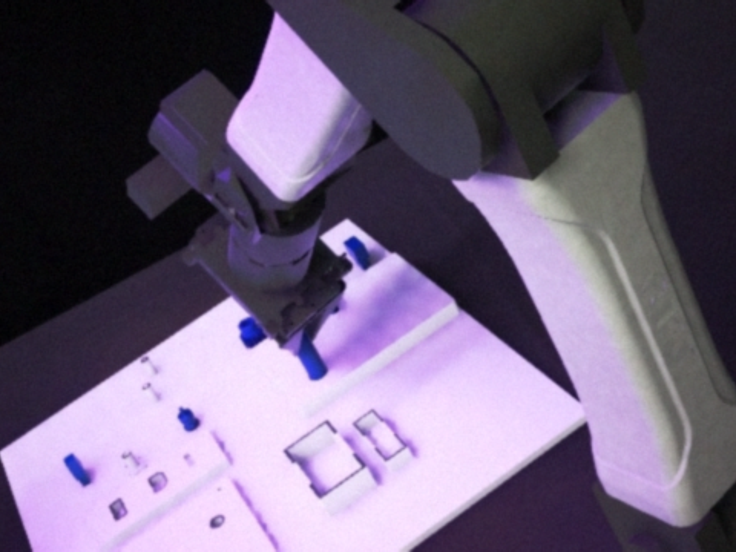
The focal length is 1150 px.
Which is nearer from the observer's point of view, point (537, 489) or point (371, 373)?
point (537, 489)

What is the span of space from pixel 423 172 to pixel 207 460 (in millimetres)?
378

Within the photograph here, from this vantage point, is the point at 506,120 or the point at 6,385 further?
the point at 6,385

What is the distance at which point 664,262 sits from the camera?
0.47 m

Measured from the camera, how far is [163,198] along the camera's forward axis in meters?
0.78

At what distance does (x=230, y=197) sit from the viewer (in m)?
0.65

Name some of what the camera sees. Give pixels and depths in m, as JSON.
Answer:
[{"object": "blue upright peg", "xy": [312, 367], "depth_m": 0.891}]

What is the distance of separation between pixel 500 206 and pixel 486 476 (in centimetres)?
36.2

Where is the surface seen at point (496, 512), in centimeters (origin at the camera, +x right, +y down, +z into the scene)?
(8.3, 15.4, 75.0)

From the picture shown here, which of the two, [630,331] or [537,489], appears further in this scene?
[537,489]

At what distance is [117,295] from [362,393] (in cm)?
38.5

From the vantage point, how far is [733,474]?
0.52 metres

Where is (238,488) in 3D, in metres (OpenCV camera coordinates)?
(-0.097, 0.159, 0.857)

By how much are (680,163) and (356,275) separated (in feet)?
0.94

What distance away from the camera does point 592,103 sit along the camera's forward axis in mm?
438

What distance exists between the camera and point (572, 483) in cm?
74.4

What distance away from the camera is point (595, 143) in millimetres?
430

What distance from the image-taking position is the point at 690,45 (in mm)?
1096
